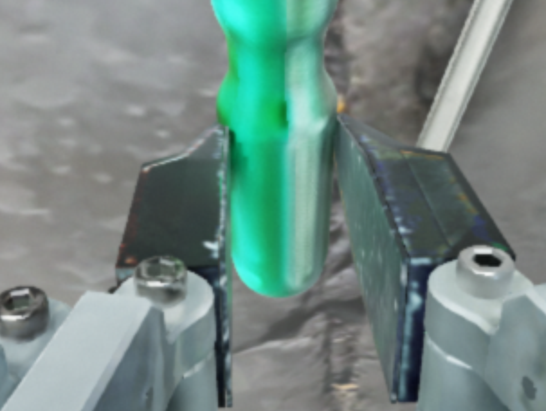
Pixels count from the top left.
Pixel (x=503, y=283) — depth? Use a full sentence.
Pixel (x=503, y=283) sits 6.9cm from the camera.

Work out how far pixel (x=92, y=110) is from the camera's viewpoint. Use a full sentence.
The camera sees pixel (x=92, y=110) at a depth of 20.3cm.

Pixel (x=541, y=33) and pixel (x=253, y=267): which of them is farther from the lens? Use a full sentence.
Measured from the camera, the farther of pixel (x=541, y=33) and pixel (x=253, y=267) is pixel (x=541, y=33).

